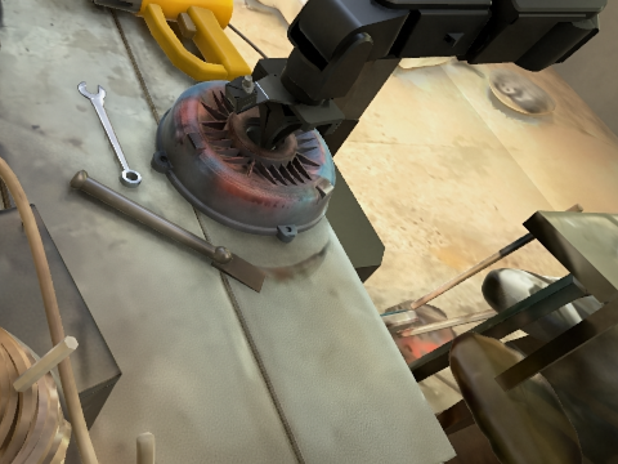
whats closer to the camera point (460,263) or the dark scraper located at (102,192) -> The dark scraper located at (102,192)
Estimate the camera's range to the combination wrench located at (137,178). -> About 61.7 centimetres
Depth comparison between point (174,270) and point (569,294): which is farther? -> Point (569,294)
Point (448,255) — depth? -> About 238.1 centimetres
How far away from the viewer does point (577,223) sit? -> About 108.0 centimetres
